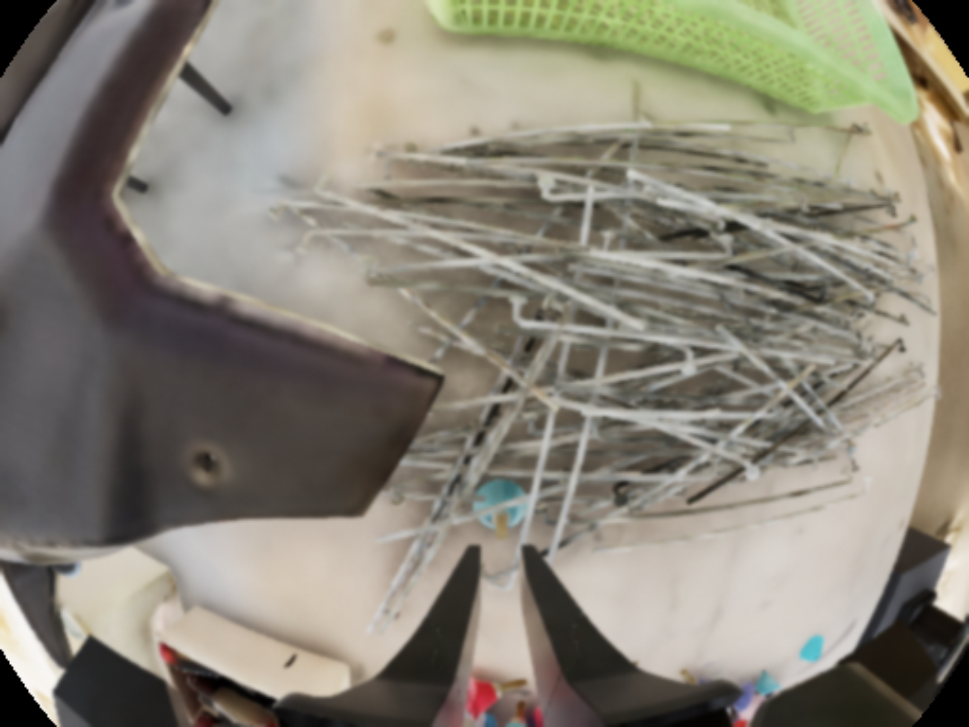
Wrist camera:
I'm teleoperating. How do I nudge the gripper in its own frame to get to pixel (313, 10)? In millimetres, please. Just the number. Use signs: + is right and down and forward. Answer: -99, -235, 104
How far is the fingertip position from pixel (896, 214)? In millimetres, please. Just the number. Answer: 305
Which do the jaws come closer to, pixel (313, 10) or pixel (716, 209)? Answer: pixel (716, 209)
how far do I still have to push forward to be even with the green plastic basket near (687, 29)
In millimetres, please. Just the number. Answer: 91
